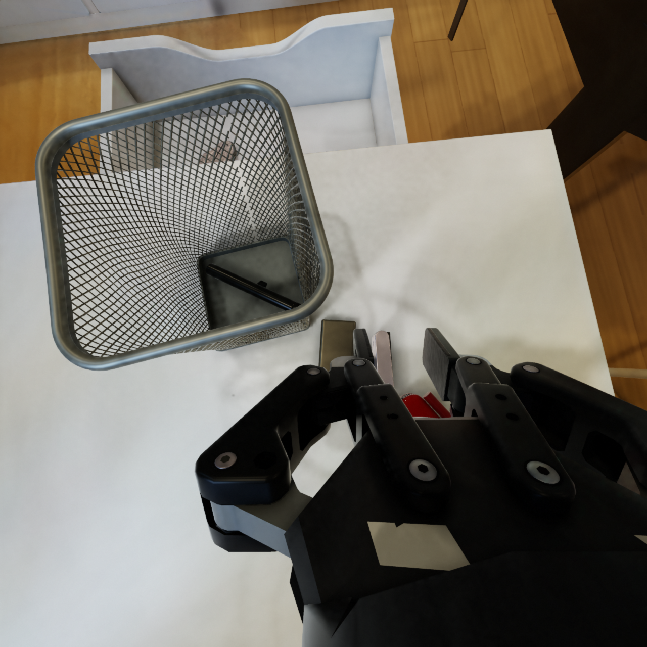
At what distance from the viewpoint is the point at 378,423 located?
81 millimetres

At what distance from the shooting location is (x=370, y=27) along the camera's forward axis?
1.042ft

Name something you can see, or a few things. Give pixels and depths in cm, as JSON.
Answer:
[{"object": "black cylinder", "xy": [281, 300], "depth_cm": 20.2}]

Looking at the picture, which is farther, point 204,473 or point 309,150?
point 309,150

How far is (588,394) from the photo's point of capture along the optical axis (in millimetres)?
96

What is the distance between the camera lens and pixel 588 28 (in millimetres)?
371

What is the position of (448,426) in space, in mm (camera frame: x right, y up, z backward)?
(37, -30, -89)

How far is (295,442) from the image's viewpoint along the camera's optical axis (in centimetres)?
10.2

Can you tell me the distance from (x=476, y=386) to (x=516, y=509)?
0.039m

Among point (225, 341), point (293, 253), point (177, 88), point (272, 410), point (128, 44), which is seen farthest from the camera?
point (177, 88)

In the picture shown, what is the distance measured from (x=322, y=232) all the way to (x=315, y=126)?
0.370 metres

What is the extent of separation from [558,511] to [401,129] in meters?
0.345

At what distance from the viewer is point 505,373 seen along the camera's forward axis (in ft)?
0.394

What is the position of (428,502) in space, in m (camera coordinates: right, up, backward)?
(0.021, -0.037, -0.061)

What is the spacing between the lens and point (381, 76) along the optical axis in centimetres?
33.4

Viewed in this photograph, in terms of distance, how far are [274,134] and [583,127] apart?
1.446ft

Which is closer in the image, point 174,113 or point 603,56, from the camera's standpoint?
point 174,113

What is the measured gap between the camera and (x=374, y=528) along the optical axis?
61 millimetres
